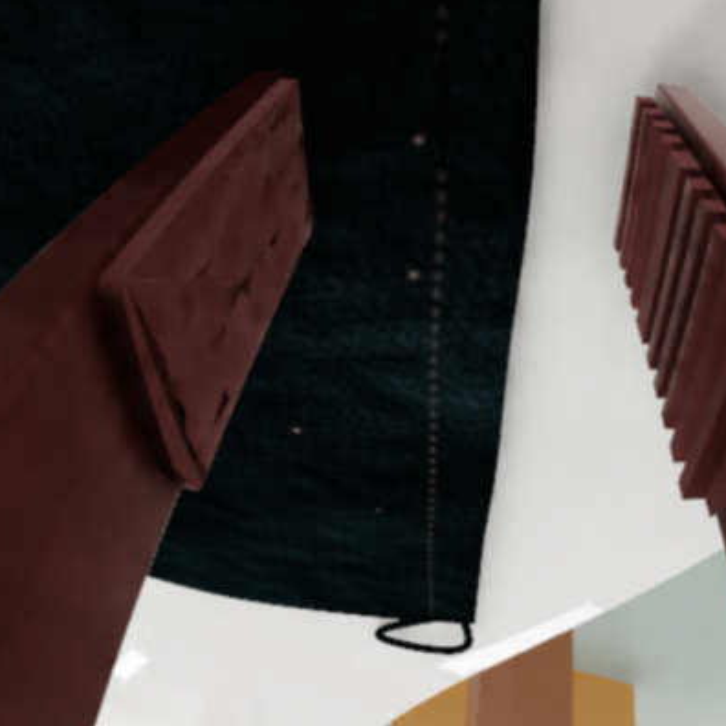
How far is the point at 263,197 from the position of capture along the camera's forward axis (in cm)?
6.3

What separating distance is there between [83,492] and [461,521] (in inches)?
3.93

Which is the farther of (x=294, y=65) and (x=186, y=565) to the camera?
(x=186, y=565)

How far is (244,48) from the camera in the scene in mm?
75

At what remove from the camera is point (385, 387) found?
10.8 cm

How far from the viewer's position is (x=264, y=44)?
0.242 feet

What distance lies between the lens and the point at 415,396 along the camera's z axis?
0.355 ft

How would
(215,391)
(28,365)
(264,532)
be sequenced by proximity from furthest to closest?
(264,532), (215,391), (28,365)

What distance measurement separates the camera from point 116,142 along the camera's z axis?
0.087 m

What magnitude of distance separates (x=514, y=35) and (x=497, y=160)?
0.055ft

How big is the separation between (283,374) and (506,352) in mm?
38

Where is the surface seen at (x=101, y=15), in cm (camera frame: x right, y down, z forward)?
(-3.9, -4.6, 7.5)

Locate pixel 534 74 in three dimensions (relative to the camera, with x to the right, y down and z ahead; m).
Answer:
(0.020, -0.035, 0.070)

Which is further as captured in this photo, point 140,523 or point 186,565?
point 186,565

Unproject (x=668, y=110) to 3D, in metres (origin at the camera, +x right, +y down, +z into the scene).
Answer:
(0.032, -0.027, 0.059)

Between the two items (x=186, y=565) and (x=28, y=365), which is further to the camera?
(x=186, y=565)

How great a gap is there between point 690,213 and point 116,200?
0.151ft

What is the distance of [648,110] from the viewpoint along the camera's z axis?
0.059 meters

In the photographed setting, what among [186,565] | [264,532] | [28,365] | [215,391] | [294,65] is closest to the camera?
[28,365]

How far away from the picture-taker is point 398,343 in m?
0.101

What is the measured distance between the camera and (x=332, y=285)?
96 millimetres

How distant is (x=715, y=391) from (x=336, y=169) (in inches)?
2.32

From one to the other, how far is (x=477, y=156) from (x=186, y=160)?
42 mm
